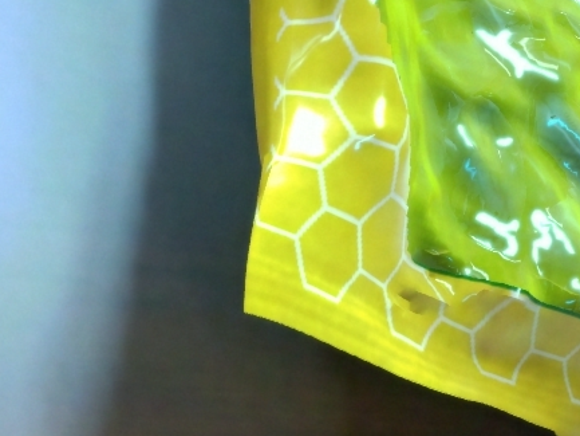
| distance camera to pixel (299, 39) (cm) | 36.2 |
| distance camera to pixel (359, 345) (cm) | 36.0 |
| depth at pixel (214, 314) (cm) | 37.9 |
| pixel (480, 366) camera depth (cm) | 38.2 |
